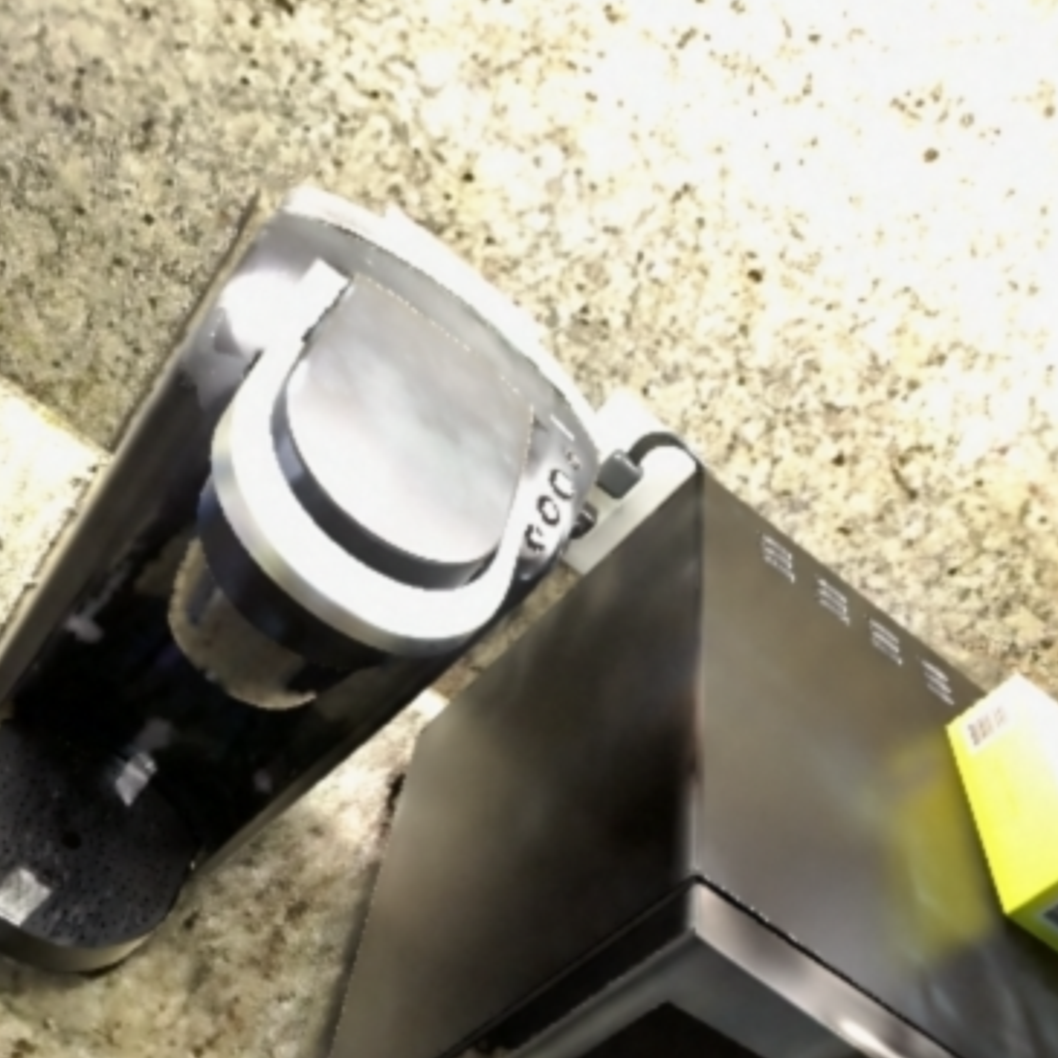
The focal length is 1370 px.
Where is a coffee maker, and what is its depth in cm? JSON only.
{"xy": [279, 607], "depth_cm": 51.6}
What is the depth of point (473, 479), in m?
0.549
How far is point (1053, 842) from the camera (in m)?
0.624
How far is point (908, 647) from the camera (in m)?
0.775
